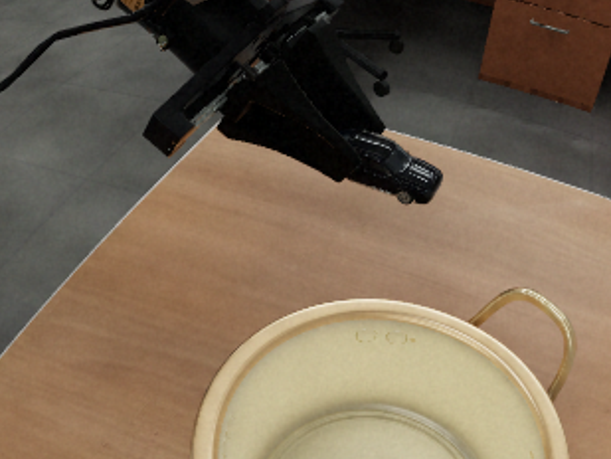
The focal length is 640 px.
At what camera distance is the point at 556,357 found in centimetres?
37.6

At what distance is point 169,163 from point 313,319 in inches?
60.77

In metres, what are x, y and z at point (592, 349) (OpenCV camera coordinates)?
(0.188, 0.075, 0.382)

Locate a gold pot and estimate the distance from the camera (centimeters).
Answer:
[364, 448], 32.3 centimeters

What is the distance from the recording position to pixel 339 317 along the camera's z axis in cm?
30.5

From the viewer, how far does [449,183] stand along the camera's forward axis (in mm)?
508

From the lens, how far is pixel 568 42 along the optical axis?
2.03 m

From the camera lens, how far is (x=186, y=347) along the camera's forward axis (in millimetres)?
372

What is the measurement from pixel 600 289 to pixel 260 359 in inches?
10.73

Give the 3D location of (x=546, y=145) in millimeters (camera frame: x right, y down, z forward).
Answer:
(779, -287, 1959)

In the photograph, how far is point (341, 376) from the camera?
0.33m

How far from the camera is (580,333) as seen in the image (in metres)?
0.39

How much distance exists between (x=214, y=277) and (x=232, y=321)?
0.04m

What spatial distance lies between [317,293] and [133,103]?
1779 mm

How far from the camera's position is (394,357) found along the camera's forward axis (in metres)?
0.32
